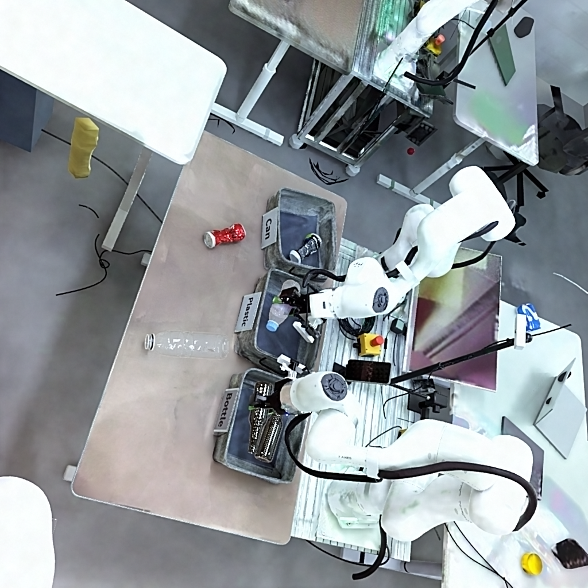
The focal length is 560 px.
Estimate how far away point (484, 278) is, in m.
2.25
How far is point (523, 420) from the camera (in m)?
2.23
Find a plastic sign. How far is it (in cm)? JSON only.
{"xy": [249, 308], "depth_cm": 168.8}
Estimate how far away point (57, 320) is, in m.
2.30
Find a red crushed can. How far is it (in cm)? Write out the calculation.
Location: (211, 237)
Edge pixels: (204, 240), (244, 230)
Size in the image = sqrt((244 - 204)^2 + (240 - 230)^2) = 41 px
True size: about 13.1 cm
Depth = focal length * true size / size in the image = 560 * 13.1 / 41 = 178.9 cm
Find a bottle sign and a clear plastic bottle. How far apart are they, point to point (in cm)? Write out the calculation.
Bottle sign: at (228, 397), depth: about 156.6 cm
Clear plastic bottle: at (212, 346), depth: about 156.3 cm
Offset across the image: about 15.0 cm
Depth offset = 156.6 - 156.3 = 0.3 cm
Distance = sqrt(offset across the image^2 + depth offset^2) = sqrt(15.0^2 + 0.3^2) = 15.0 cm
